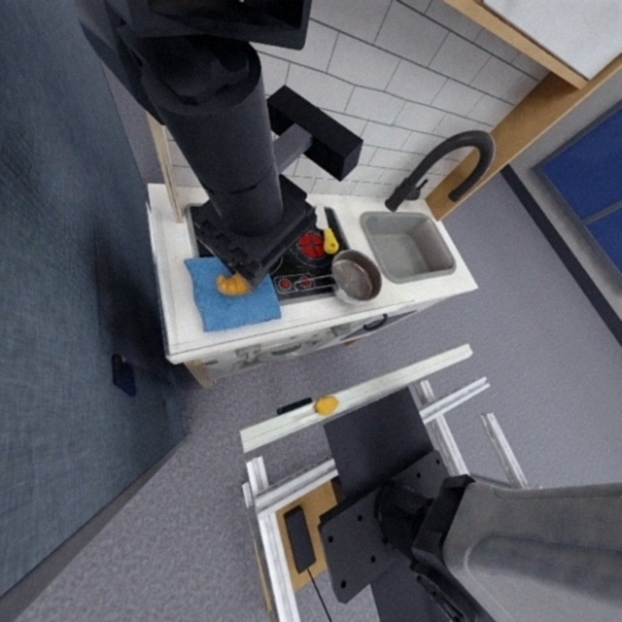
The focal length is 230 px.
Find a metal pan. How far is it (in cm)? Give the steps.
Location: (349, 271)
Opposite edges: (335, 294), (346, 249)
Size in pixels = sqrt((346 - 335)^2 + (294 - 249)^2) = 46 px
Actual size ≈ 8.3 cm
Distance from the camera = focal length * actual size / size in pixels = 230 * 8.3 / 46 = 41.5 cm
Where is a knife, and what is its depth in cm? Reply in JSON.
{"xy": [331, 240], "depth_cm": 41.2}
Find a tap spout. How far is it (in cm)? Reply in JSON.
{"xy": [487, 143], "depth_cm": 40.8}
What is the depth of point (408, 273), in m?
0.584
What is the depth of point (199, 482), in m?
0.731
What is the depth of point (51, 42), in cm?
33.0
